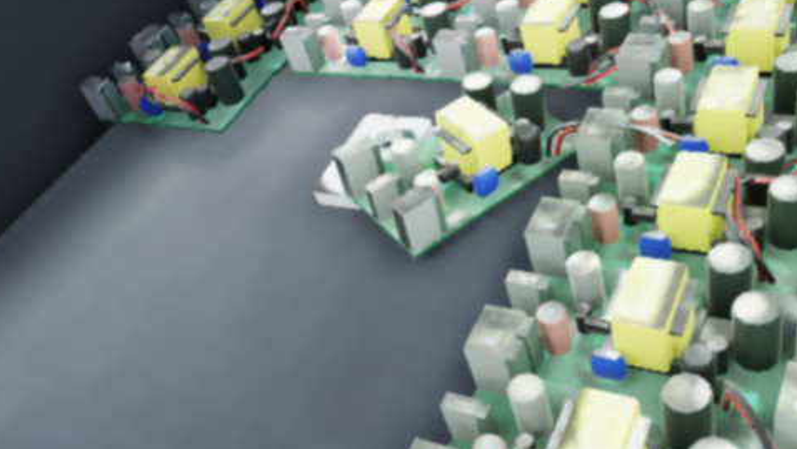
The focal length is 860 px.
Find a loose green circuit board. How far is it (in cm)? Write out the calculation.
Pixel: (434, 196)
Endpoints: (363, 211), (543, 94)
Span in the image = sqrt((543 - 363)**2 + (211 - 94)**2) = 215 px
Physical span ~ 5.4 cm
Depth = focal length * physical span / span in the image = 860 * 5.4 / 215 = 21.6 cm
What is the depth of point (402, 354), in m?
0.188
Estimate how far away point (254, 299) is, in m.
0.213
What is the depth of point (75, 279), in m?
0.238
